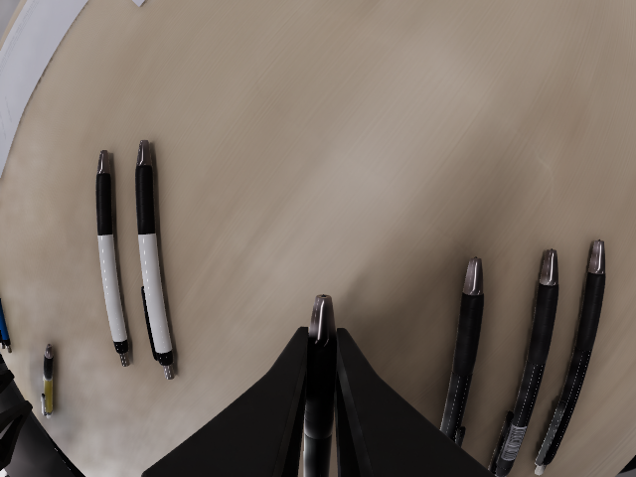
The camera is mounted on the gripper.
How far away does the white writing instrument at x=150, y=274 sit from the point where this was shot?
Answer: 15.5 cm.
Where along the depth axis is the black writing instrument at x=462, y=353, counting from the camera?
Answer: 12.1 cm.
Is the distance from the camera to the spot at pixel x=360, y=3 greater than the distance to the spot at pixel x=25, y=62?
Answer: No.
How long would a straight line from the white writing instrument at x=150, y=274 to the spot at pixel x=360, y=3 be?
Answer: 18.1 cm.
